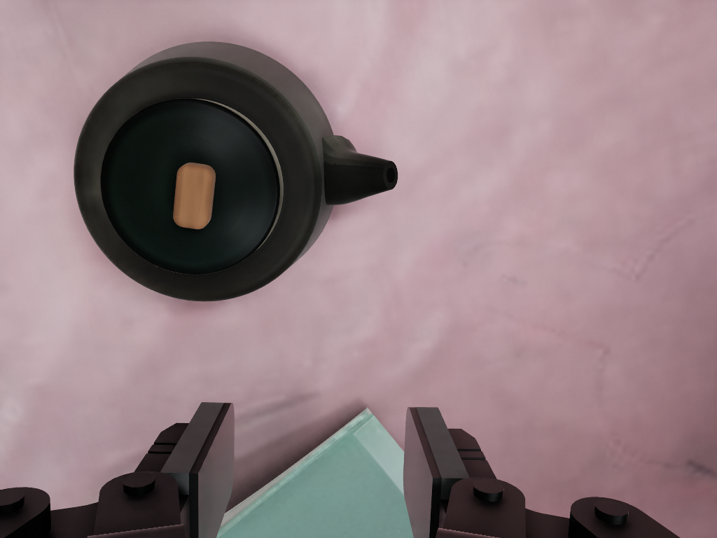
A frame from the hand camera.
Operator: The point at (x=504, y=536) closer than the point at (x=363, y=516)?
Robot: yes
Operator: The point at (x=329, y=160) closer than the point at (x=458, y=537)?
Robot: no
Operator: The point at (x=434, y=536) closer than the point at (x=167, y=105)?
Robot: yes
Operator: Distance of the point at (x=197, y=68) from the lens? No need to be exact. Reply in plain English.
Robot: The distance between the lens and the point at (x=197, y=68) is 22 centimetres.
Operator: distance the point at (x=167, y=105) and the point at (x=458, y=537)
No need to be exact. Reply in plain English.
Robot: A straight line from the point at (x=167, y=105) to the point at (x=458, y=537) would be 17 centimetres long.
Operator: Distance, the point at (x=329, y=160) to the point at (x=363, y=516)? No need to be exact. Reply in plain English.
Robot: The point at (x=329, y=160) and the point at (x=363, y=516) are 19 centimetres apart.
